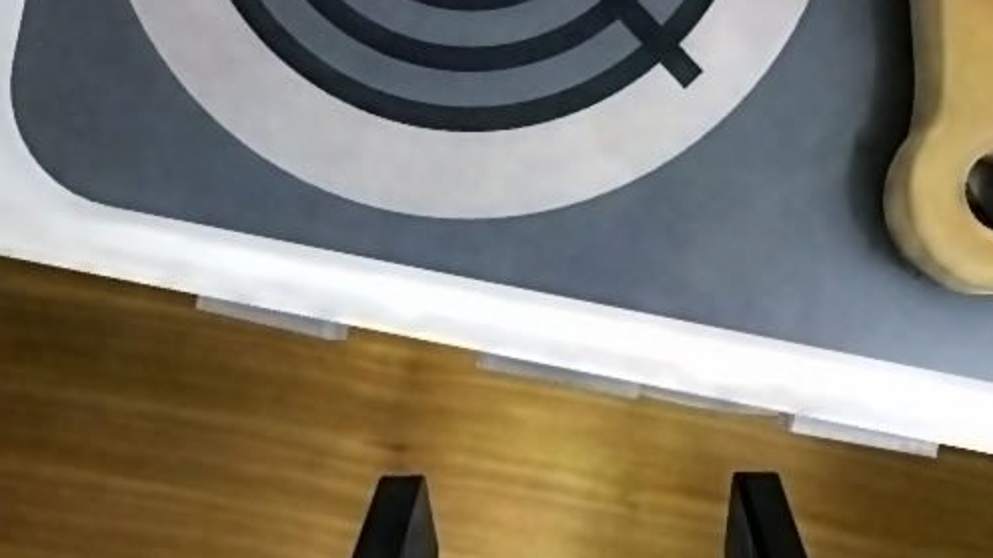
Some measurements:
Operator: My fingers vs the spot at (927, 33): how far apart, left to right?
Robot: right by 51 millimetres
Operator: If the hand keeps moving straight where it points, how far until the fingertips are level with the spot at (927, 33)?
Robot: about 32 millimetres
